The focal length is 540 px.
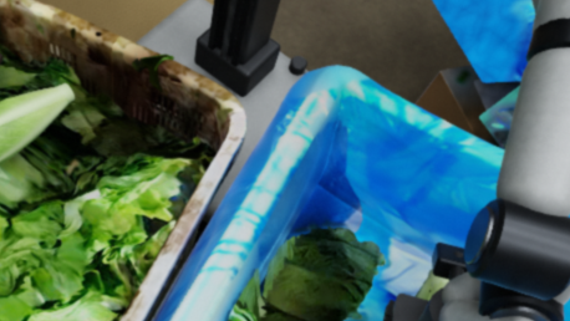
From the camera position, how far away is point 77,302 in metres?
0.626

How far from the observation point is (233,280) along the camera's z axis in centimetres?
57.5

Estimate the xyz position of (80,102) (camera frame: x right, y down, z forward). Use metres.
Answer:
(-0.329, -0.093, 0.831)

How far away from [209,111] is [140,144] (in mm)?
125

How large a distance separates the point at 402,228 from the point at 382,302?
0.351ft

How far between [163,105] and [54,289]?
342 mm

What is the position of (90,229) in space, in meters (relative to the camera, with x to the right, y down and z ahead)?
(-0.262, 0.092, 0.688)

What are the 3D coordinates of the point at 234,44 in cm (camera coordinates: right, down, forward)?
(-11.7, -24.8, 118.6)

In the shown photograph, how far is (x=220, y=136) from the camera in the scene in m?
0.820

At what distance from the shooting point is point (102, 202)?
699 millimetres

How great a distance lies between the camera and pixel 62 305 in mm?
622

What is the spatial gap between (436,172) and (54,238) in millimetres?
500

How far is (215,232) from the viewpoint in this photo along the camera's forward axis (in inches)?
24.65

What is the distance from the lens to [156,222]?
70.8cm

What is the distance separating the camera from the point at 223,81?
1.304m

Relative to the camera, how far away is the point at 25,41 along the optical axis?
846 mm

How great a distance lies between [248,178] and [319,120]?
0.115 m
